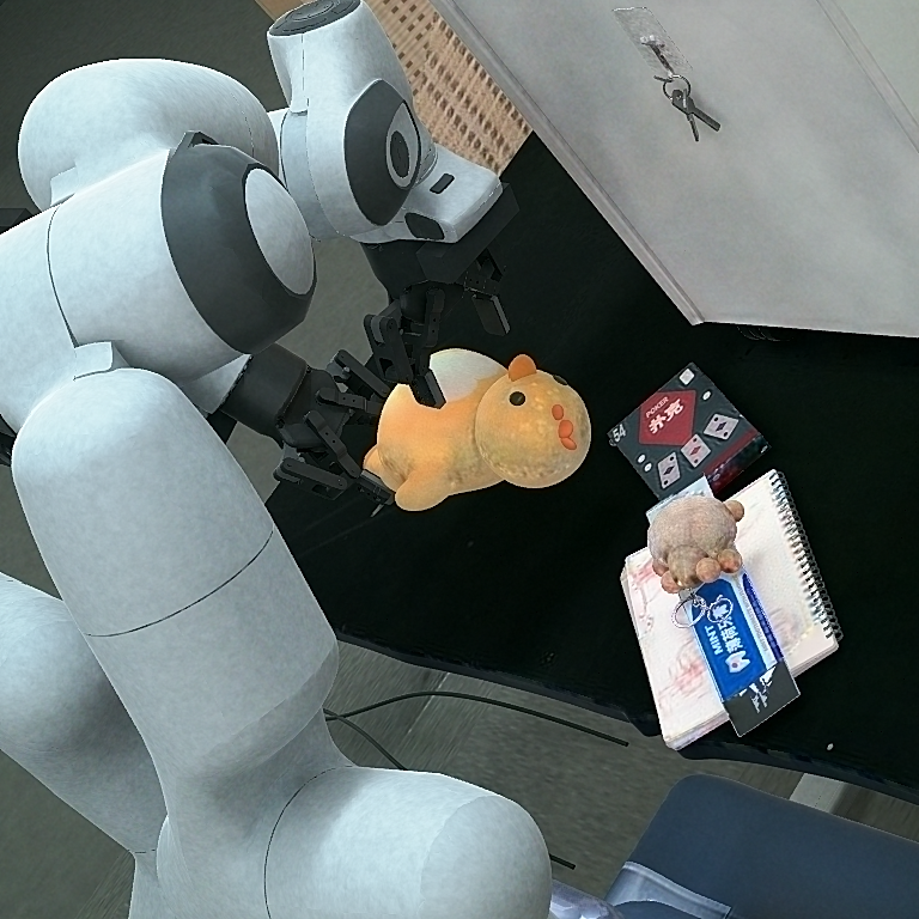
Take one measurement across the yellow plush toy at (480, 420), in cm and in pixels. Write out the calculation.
True size ~ 18.1 cm
Edge pixels: (377, 440), (582, 402)
Size in the image = sqrt((582 - 377)**2 + (440 - 402)**2) = 208 px
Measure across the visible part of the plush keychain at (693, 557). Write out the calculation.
True size ~ 9.9 cm
Edge pixels: (690, 626), (697, 495)
Size in the image = sqrt((697 - 690)**2 + (626 - 495)**2) = 131 px
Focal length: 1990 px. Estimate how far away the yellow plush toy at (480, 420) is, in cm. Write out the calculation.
Depth = focal length * true size / size in the image = 1990 * 18.1 / 208 = 173.2 cm
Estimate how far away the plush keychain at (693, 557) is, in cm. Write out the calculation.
Depth = focal length * true size / size in the image = 1990 * 9.9 / 131 = 150.4 cm
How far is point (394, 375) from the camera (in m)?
1.54
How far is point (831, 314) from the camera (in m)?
1.55
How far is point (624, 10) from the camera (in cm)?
136.3
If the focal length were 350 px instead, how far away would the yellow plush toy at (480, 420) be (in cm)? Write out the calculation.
Depth = focal length * true size / size in the image = 350 * 18.1 / 208 = 30.5 cm
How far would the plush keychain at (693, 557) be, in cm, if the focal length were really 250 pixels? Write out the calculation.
Depth = focal length * true size / size in the image = 250 * 9.9 / 131 = 18.9 cm
